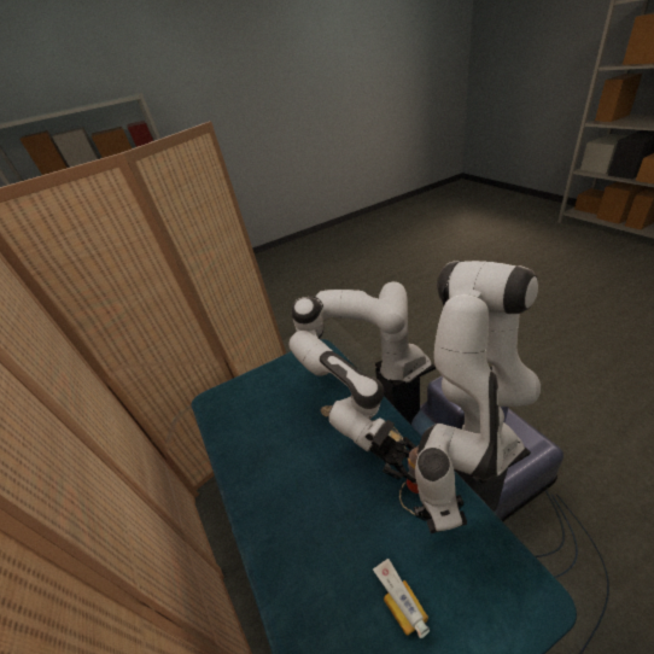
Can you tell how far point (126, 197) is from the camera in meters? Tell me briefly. Somewhere near 1.36 meters.
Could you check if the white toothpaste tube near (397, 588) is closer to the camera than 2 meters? yes
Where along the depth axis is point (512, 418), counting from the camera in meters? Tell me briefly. 1.70 meters.
